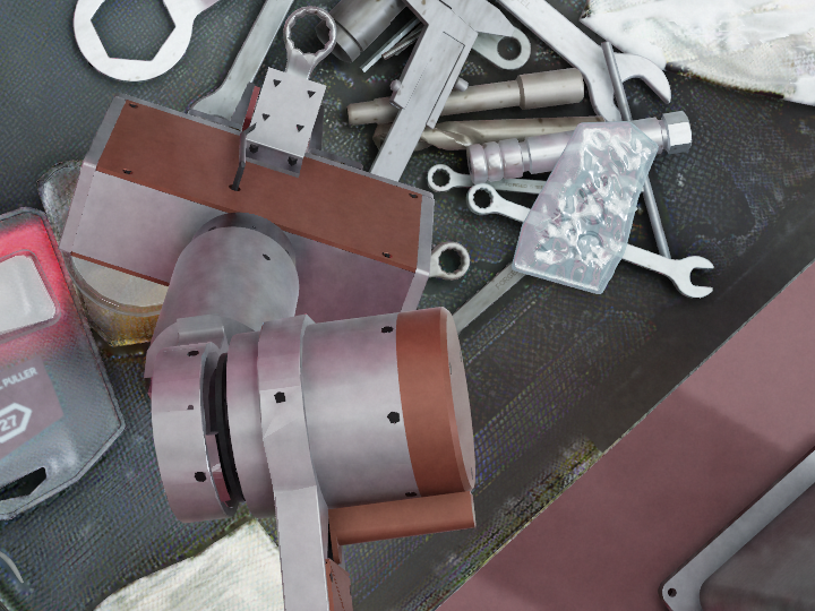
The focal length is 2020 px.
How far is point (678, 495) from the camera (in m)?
1.481
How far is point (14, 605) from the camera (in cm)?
98.0
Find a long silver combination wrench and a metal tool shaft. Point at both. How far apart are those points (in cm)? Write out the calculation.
Long silver combination wrench: pixel (297, 58), depth ≈ 100.6 cm
Metal tool shaft: pixel (550, 86), depth ≈ 102.4 cm
Gap across the image ≈ 13.0 cm
Depth gap = 102.4 - 100.6 = 1.8 cm
Straight-line distance = √(gap across the image² + depth gap²) = √(13.0² + 1.8²) = 13.1 cm
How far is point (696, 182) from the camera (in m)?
1.041
